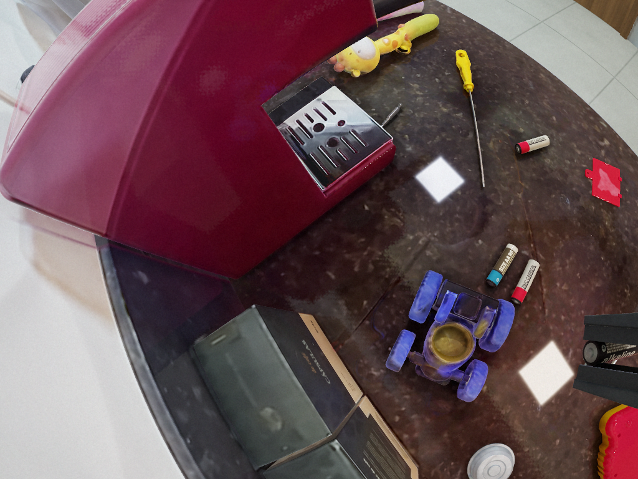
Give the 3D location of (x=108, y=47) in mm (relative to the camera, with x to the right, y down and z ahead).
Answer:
(-99, -90, 105)

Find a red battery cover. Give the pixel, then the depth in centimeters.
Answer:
[609, 174], 28.1 centimeters

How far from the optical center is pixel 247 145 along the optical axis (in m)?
0.216

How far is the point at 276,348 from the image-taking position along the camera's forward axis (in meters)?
0.209

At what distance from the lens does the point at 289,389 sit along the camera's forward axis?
0.651 feet

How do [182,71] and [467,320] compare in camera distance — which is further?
[467,320]

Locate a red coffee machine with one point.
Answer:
[157, 105]

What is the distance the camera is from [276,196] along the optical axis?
0.290 m

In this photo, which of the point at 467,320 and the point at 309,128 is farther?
the point at 309,128

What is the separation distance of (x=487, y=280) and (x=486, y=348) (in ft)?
0.247

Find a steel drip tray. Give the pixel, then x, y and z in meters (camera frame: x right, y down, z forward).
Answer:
[342, 102], at (0.031, -0.175, 0.376)

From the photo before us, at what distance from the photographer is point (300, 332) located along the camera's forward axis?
273 millimetres

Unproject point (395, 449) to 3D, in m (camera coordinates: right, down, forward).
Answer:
(0.076, 0.209, 0.258)

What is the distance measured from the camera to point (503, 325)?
0.800ft

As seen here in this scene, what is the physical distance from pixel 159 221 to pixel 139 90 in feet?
0.369

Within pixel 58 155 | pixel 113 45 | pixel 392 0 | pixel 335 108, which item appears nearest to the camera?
pixel 113 45

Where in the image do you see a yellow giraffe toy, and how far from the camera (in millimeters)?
[354, 64], 394 millimeters

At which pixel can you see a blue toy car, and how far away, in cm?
(461,330), 26.8 cm

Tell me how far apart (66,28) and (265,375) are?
1.007 ft

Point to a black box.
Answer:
(288, 368)

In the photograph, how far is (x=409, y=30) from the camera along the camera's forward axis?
0.397m

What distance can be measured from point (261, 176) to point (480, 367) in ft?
0.869

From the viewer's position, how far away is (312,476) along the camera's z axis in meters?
0.174
